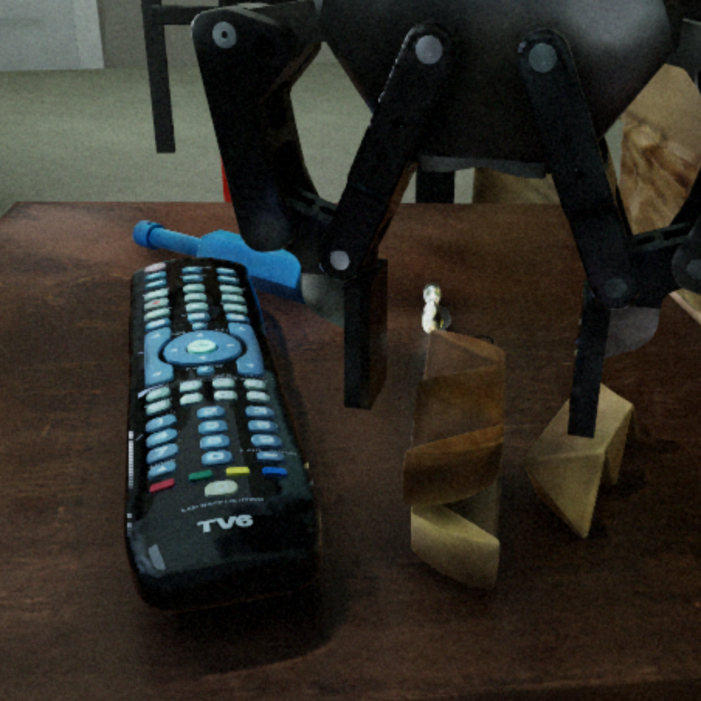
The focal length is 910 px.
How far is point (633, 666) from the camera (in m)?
0.22
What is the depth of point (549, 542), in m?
0.26
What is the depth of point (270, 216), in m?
0.23
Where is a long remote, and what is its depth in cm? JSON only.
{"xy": [214, 354], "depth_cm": 29.9}
